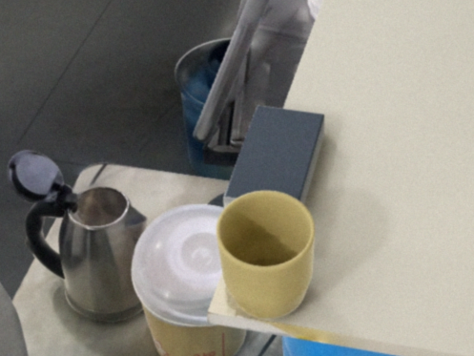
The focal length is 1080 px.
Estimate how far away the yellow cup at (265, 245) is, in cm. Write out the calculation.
True size ≈ 10.7 cm
Opposite edges: (265, 190), (265, 318)
Apparent size = 318 - 190 = 128 px
Distance from the camera = focal length * true size / apparent size = 1080 * 10.7 / 128 = 90.3 cm
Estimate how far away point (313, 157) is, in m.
1.039
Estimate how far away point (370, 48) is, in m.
1.202
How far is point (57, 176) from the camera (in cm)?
172.3
